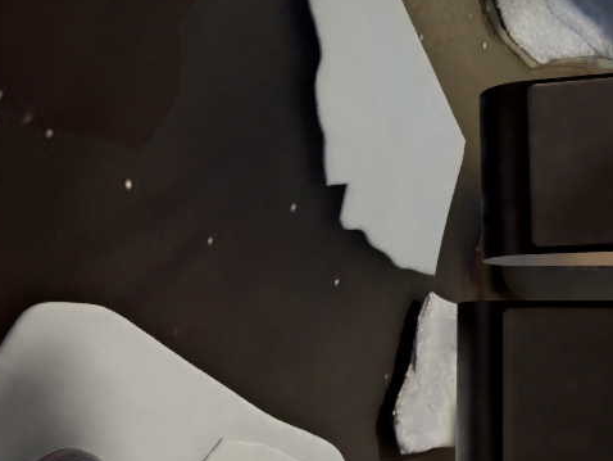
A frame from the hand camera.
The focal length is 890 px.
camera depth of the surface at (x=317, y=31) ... 237 mm
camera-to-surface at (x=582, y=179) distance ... 139 mm
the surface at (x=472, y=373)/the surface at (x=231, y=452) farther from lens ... the surface at (x=231, y=452)
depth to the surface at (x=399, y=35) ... 262 mm
